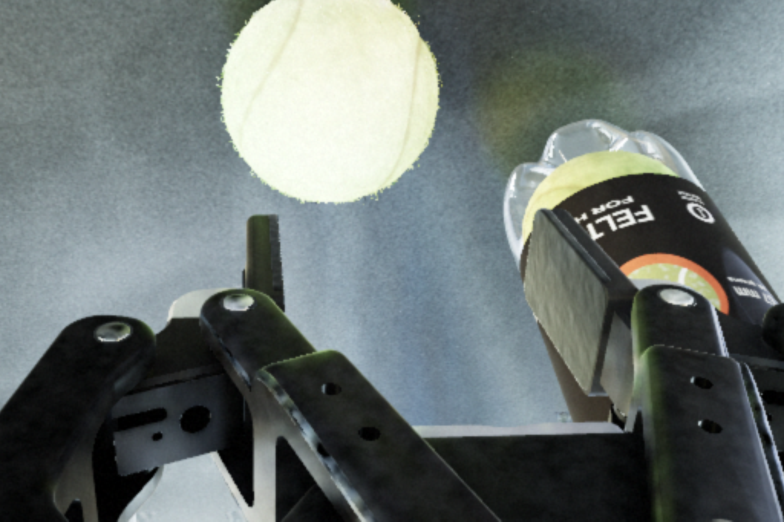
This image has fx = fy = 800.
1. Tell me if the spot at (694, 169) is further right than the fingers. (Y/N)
Y.
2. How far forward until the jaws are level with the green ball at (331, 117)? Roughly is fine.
6 centimetres.
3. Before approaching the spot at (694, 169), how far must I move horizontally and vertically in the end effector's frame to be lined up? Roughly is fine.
Move the gripper 15 centimetres to the right and 4 centimetres down.
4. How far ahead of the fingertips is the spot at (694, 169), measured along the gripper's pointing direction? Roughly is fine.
14 centimetres.
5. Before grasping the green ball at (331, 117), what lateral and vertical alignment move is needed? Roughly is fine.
1 centimetre left and 1 centimetre up.
